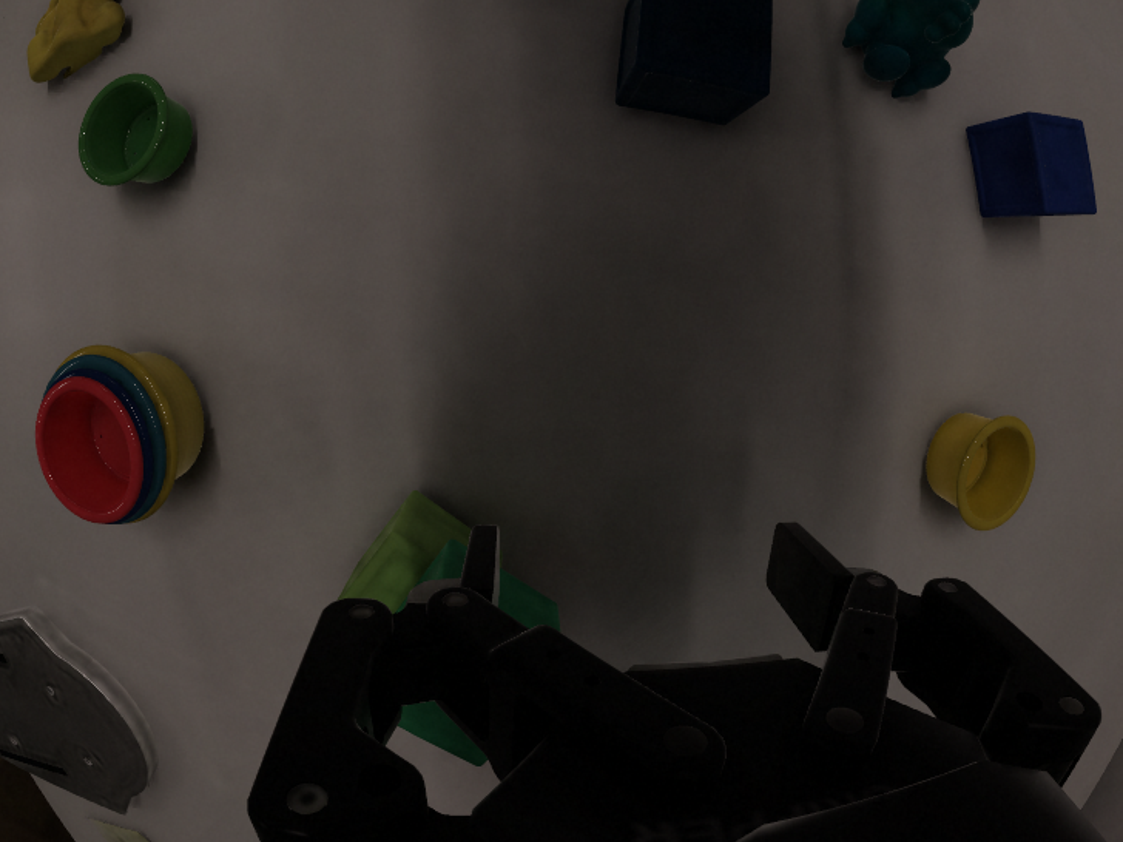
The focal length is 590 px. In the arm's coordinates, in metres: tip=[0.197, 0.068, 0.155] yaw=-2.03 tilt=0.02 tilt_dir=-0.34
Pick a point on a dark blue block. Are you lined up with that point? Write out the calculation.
Dark blue block: at (685, 62)
Where the gripper would land: (589, 441)
Error right in the picture ≈ 0.026 m
Error up in the picture ≈ 0.164 m
Picture right, in the arm's axes = (cos(yaw), sin(yaw)) = (cos(-2.03), sin(-2.03)) = (-0.443, -0.896)
Picture up, in the arm's axes = (-sin(yaw), cos(yaw)) = (0.896, -0.443)
Move = error right * picture right + error up * picture up = 0.026 * (-0.443, -0.896) + 0.164 * (0.896, -0.443) = (0.135, -0.096) m
Goal = tip + move = (0.197, 0.068) + (0.135, -0.096) = (0.332, -0.028) m
Distance to move = sqrt(0.135^2 + (-0.096)^2) = 0.166 m
Lined up (within 0.02 m)? 0.166 >= 0.02, so no
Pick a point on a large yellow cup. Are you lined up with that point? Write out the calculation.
Large yellow cup: at (176, 387)
Where the gripper would land: (589, 441)
Error right in the picture ≈ -0.199 m
Error up in the picture ≈ 0.028 m
Picture right, in the arm's axes = (cos(yaw), sin(yaw)) = (cos(-2.03), sin(-2.03)) = (-0.443, -0.896)
Picture up, in the arm's axes = (-sin(yaw), cos(yaw)) = (0.896, -0.443)
Move = error right * picture right + error up * picture up = -0.199 * (-0.443, -0.896) + 0.028 * (0.896, -0.443) = (0.113, 0.166) m
Goal = tip + move = (0.197, 0.068) + (0.113, 0.166) = (0.310, 0.234) m
Distance to move = sqrt(0.113^2 + 0.166^2) = 0.201 m
Lined up (within 0.02 m)? 0.201 >= 0.02, so no
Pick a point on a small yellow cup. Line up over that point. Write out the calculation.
Small yellow cup: at (1003, 455)
Where the gripper would land: (589, 441)
Error right in the picture ≈ 0.250 m
Error up in the picture ≈ 0.000 m
Picture right, in the arm's axes = (cos(yaw), sin(yaw)) = (cos(-2.03), sin(-2.03)) = (-0.443, -0.896)
Picture up, in the arm's axes = (-sin(yaw), cos(yaw)) = (0.896, -0.443)
Move = error right * picture right + error up * picture up = 0.250 * (-0.443, -0.896) + 0.000 * (0.896, -0.443) = (-0.111, -0.224) m
Goal = tip + move = (0.197, 0.068) + (-0.111, -0.224) = (0.086, -0.156) m
Distance to move = sqrt((-0.111)^2 + (-0.224)^2) = 0.250 m
Lined up before moving (within 0.02 m)? 0.250 >= 0.02, so no
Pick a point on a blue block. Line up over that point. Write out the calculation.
Blue block: at (1032, 147)
Where the gripper would land: (589, 441)
Error right in the picture ≈ 0.217 m
Error up in the picture ≈ 0.168 m
Picture right, in the arm's axes = (cos(yaw), sin(yaw)) = (cos(-2.03), sin(-2.03)) = (-0.443, -0.896)
Picture up, in the arm's axes = (-sin(yaw), cos(yaw)) = (0.896, -0.443)
Move = error right * picture right + error up * picture up = 0.217 * (-0.443, -0.896) + 0.168 * (0.896, -0.443) = (0.054, -0.269) m
Goal = tip + move = (0.197, 0.068) + (0.054, -0.269) = (0.251, -0.201) m
Distance to move = sqrt(0.054^2 + (-0.269)^2) = 0.274 m
Lined up before moving (within 0.02 m)? 0.274 >= 0.02, so no
